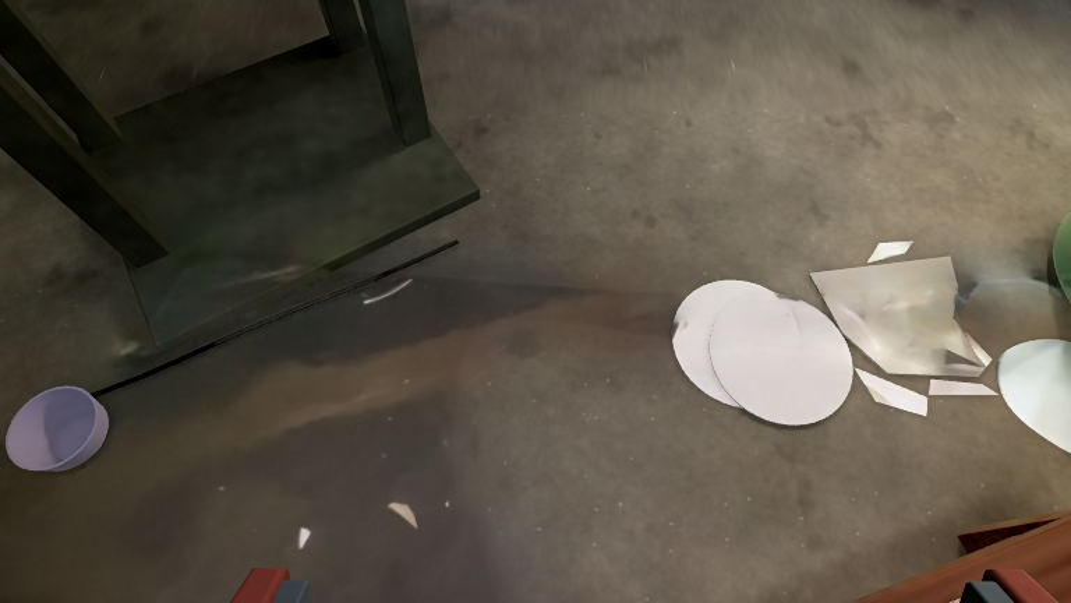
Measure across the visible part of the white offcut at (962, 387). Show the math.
Physical span ≈ 8.1 cm
Opposite edges: (930, 387), (986, 387)
Span in the image = 986 - 930 = 56 px
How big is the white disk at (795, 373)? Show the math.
Physical span ≈ 20.2 cm
Opposite edges: (728, 306), (833, 411)
Span in the image = √((833 - 728)² + (411 - 306)²) = 148 px
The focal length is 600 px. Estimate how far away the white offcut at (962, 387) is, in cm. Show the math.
Distance from the camera = focal length · physical span / span in the image = 600 · 8.1 / 56 = 86.8 cm
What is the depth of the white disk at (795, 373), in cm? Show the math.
Distance from the camera = focal length · physical span / span in the image = 600 · 20.2 / 148 = 81.9 cm
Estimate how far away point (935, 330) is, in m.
0.886
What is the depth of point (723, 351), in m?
0.863
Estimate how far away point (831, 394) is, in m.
0.836
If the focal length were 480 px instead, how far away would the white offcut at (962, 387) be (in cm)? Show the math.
Distance from the camera = focal length · physical span / span in the image = 480 · 8.1 / 56 = 69.4 cm
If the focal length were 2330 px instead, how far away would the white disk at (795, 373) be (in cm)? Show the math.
Distance from the camera = focal length · physical span / span in the image = 2330 · 20.2 / 148 = 318.0 cm
